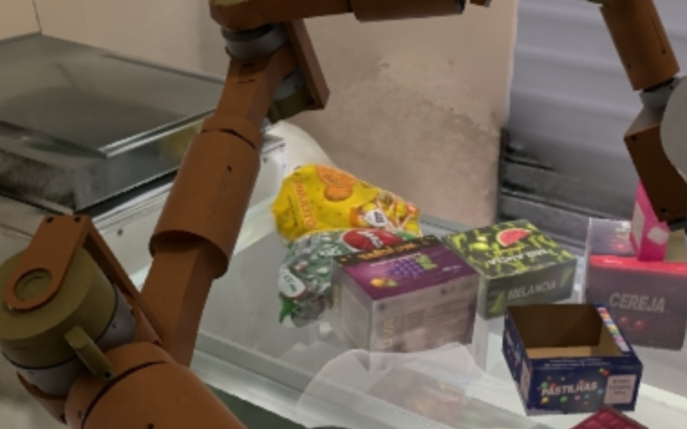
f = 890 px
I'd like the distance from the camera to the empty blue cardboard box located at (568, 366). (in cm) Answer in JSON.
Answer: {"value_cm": 88.8}
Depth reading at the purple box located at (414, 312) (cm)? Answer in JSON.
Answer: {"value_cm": 97.2}
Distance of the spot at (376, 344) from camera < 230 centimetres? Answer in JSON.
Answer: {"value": true}
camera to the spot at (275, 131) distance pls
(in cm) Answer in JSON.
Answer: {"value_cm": 253.6}
